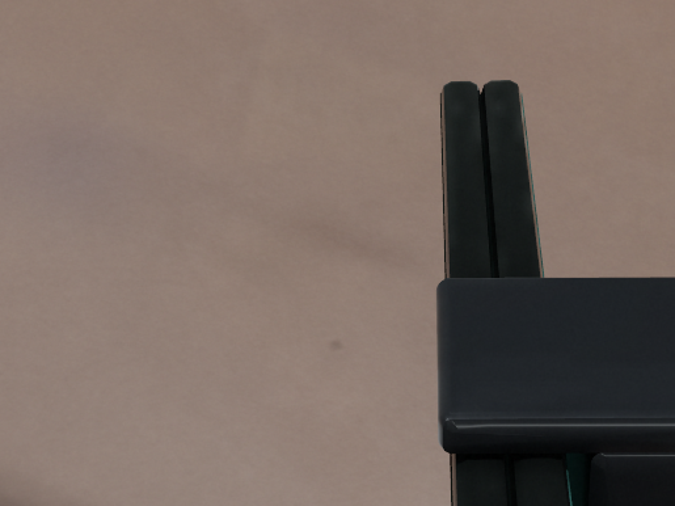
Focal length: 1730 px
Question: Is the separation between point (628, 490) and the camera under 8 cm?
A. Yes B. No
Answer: B. No

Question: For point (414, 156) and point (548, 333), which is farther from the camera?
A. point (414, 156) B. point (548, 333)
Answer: A. point (414, 156)

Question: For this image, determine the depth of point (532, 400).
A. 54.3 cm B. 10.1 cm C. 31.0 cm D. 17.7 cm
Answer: D. 17.7 cm

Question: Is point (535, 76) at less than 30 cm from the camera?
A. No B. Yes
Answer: A. No

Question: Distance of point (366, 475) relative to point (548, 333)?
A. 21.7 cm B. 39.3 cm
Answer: B. 39.3 cm

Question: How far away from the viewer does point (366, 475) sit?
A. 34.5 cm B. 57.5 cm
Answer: B. 57.5 cm

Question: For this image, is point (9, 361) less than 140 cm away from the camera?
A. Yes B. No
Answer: A. Yes

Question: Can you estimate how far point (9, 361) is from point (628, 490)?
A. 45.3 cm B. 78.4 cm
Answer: A. 45.3 cm

